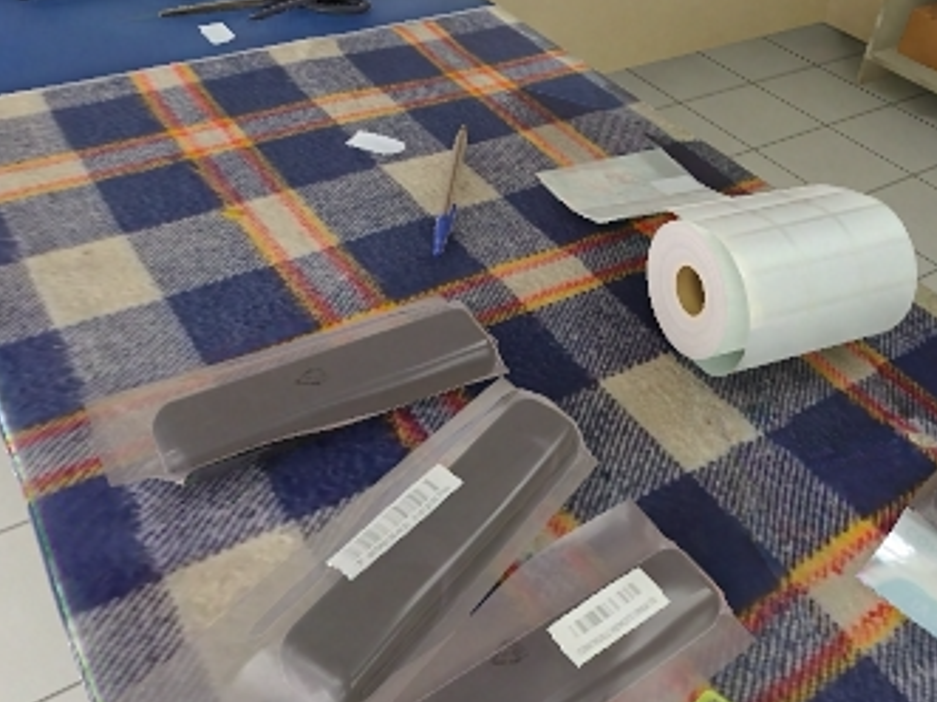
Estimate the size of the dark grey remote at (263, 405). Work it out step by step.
Actual size ≈ 19.3 cm
Opposite edges: (99, 456), (492, 335)
Size in pixels = √((492 − 99)² + (456 − 335)²) = 411 px
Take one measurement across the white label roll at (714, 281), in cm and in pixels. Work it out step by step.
Actual size ≈ 9.4 cm
Opposite edges: (696, 364), (733, 198)
Size in pixels = √((733 − 696)² + (364 − 198)²) = 170 px
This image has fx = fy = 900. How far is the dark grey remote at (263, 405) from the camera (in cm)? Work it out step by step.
Depth = focal length × actual size / size in pixels = 900 × 19.3 / 411 = 42.3 cm
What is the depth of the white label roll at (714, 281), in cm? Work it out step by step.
Depth = focal length × actual size / size in pixels = 900 × 9.4 / 170 = 49.8 cm
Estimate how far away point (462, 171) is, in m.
0.64
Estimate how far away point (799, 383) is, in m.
0.50
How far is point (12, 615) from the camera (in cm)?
142.7
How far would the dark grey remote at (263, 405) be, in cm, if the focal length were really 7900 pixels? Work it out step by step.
Depth = focal length × actual size / size in pixels = 7900 × 19.3 / 411 = 371.0 cm
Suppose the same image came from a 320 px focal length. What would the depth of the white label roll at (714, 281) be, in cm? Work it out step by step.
Depth = focal length × actual size / size in pixels = 320 × 9.4 / 170 = 17.7 cm
